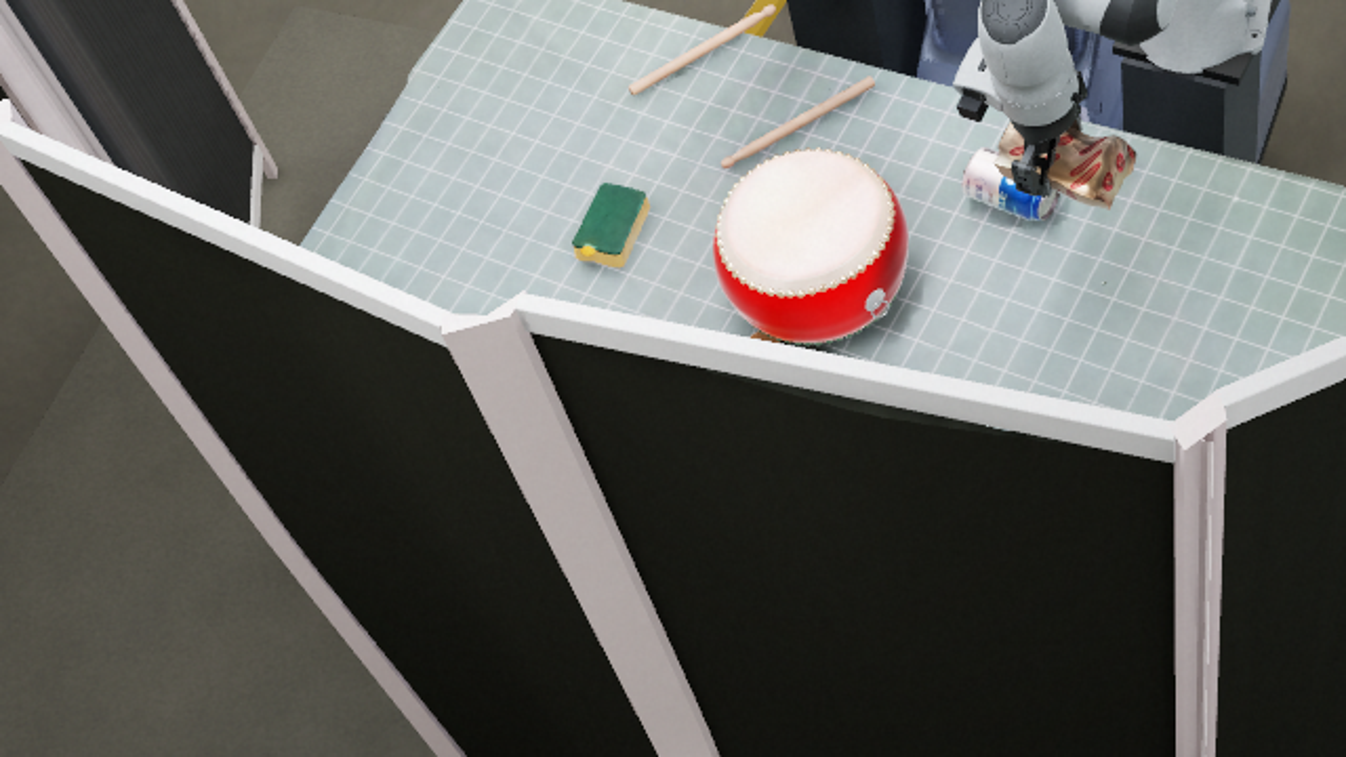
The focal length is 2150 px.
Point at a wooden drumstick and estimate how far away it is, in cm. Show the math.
Pixel: (833, 104)
Edges: (721, 165), (874, 80)
Span in pixels = sqrt((874 - 721)^2 + (165 - 80)^2) = 175 px
Real span ≈ 23.5 cm
Depth = focal length * real span / span in pixels = 2150 * 23.5 / 175 = 288.7 cm
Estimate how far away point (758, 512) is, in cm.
164.4
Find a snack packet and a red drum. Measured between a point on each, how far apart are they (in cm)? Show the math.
Snack packet: pixel (1088, 171), depth ≈ 243.5 cm
Red drum: pixel (848, 249), depth ≈ 255.6 cm
Offset across the image ≈ 27.4 cm
Depth offset = 255.6 - 243.5 = 12.1 cm
Distance = sqrt(offset across the image^2 + depth offset^2) = sqrt(27.4^2 + 12.1^2) = 30.0 cm
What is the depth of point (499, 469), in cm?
168.7
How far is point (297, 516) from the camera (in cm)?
215.0
